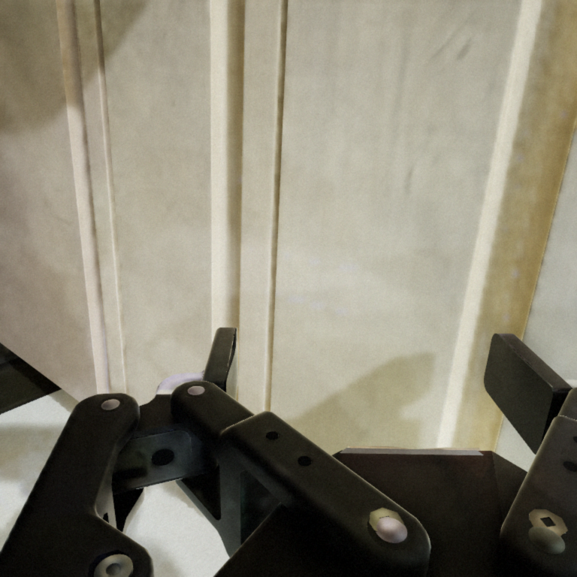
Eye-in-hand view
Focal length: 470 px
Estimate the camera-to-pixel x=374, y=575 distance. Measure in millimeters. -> 67 millimeters
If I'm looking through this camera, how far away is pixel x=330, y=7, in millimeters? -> 183 millimeters
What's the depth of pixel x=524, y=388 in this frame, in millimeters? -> 137 millimeters
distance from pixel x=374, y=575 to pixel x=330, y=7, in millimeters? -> 190 millimeters
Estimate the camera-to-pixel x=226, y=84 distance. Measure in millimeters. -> 237 millimeters
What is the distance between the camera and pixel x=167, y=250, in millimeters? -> 288 millimeters
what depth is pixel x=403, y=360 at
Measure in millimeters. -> 202 millimeters
